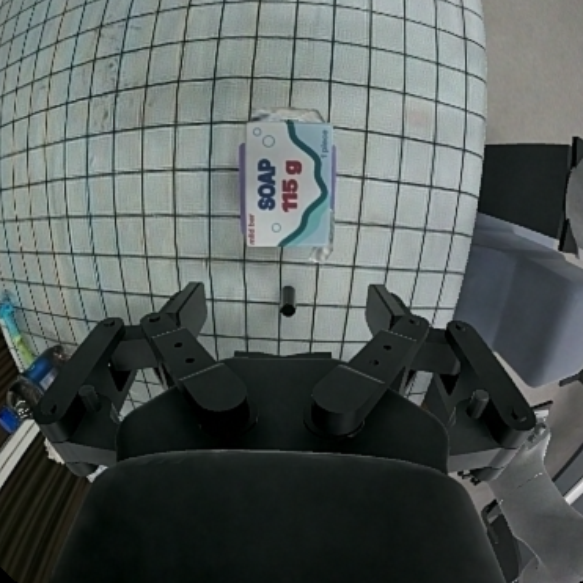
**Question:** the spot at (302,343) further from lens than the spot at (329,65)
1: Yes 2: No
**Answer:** 1

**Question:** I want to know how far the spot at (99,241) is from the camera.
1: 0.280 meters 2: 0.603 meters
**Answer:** 1

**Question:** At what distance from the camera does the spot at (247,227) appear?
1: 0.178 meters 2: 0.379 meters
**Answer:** 1

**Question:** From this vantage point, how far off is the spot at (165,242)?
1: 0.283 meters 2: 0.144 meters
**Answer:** 1

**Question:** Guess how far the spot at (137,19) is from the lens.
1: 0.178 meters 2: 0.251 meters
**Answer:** 1

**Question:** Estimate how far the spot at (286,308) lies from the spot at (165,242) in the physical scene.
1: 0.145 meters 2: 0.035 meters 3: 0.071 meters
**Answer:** 1

